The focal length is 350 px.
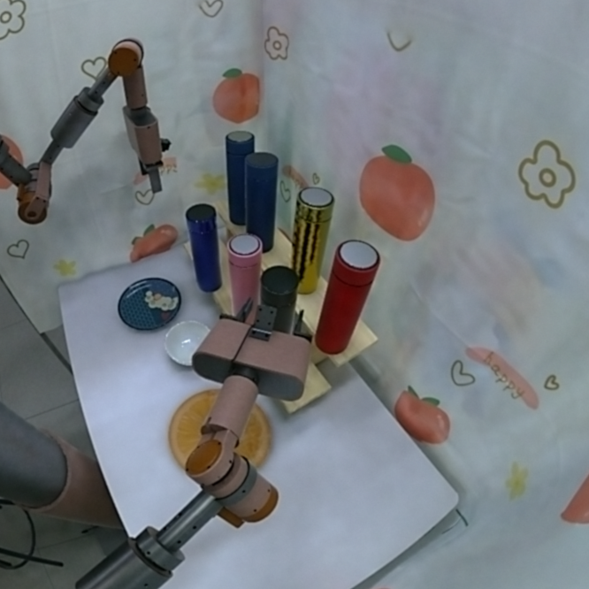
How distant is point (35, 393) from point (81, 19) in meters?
1.58

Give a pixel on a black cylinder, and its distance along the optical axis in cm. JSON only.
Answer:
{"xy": [279, 285], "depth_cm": 55.7}

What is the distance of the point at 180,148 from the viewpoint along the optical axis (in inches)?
30.94

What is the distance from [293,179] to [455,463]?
73.9cm

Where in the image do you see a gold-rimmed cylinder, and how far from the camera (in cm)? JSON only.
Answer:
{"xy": [311, 198], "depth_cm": 55.4}

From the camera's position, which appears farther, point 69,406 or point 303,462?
point 69,406

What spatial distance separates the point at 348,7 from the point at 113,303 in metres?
0.86

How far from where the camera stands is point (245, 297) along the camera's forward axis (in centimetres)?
69.1

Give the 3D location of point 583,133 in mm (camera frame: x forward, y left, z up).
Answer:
(256, -313, 157)

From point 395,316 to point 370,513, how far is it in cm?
40.1

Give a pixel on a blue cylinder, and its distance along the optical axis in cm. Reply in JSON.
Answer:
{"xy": [268, 162], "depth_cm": 61.4}

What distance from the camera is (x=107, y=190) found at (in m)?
0.74

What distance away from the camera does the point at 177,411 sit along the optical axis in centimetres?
68.2

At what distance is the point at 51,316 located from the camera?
90.5cm

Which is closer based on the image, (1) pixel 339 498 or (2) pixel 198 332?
(1) pixel 339 498

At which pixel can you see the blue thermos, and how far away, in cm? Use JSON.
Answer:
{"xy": [209, 250], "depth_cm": 71.7}

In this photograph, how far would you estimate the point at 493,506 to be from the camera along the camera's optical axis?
506 millimetres

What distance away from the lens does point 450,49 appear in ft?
1.10

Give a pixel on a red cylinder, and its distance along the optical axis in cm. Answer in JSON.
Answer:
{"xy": [355, 256], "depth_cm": 46.9}

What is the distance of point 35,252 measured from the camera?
0.74 metres

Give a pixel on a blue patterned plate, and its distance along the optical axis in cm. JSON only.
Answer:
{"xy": [149, 298], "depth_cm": 86.6}

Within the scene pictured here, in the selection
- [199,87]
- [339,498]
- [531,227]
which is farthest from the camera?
[199,87]

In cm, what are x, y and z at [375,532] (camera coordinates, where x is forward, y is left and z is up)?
(56.8, -15.7, -47.1)
